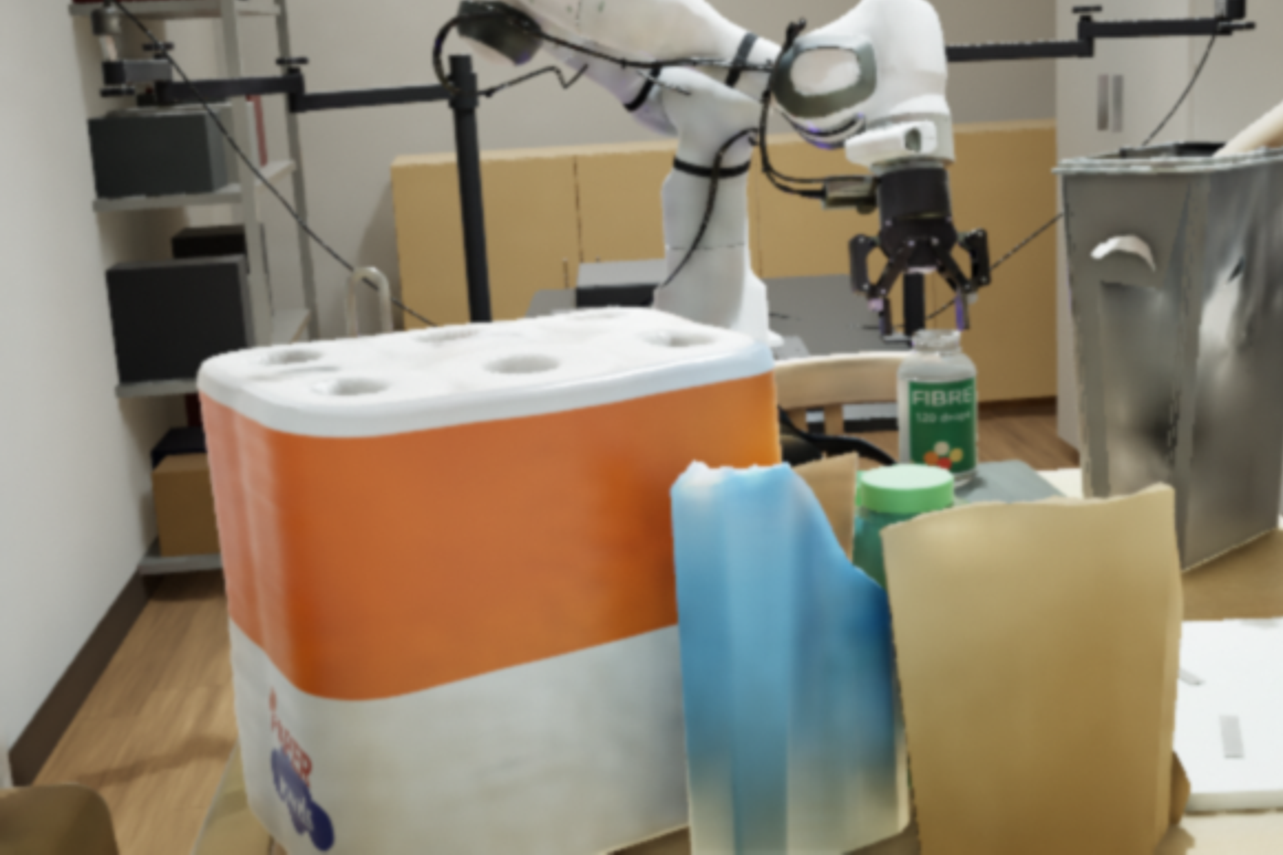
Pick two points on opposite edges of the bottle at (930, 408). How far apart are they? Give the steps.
Actual size ~ 7.8 cm
Edges: (899, 409), (975, 407)
Apparent size = sqrt((975 - 899)**2 + (409 - 407)**2) = 76 px
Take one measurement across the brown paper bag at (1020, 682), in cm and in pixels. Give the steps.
Actual size ~ 16.6 cm
Edges: (901, 695), (1178, 665)
Apparent size = sqrt((1178 - 901)**2 + (695 - 665)**2) = 279 px
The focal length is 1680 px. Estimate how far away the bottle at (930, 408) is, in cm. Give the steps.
Depth = focal length * actual size / apparent size = 1680 * 7.8 / 76 = 172.4 cm
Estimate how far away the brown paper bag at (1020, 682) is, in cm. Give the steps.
Depth = focal length * actual size / apparent size = 1680 * 16.6 / 279 = 100.0 cm
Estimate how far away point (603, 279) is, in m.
2.929
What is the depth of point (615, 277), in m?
2.949
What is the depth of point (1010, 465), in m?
1.813
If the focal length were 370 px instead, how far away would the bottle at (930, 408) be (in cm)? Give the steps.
Depth = focal length * actual size / apparent size = 370 * 7.8 / 76 = 38.0 cm
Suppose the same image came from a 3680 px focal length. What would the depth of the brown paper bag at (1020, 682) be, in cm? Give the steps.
Depth = focal length * actual size / apparent size = 3680 * 16.6 / 279 = 219.0 cm
